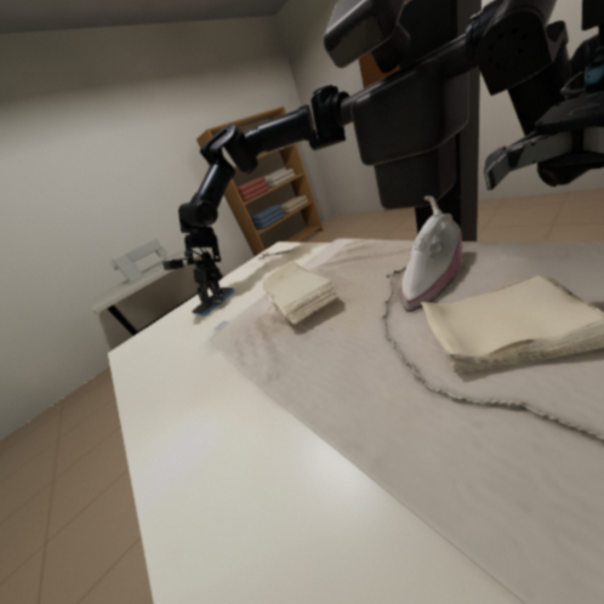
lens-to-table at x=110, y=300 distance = 2098 millimetres
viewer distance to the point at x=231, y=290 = 866 millimetres
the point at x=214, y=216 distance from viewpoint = 770 millimetres
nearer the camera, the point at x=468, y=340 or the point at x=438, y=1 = the point at x=468, y=340
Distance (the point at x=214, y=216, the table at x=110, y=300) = 1925 millimetres
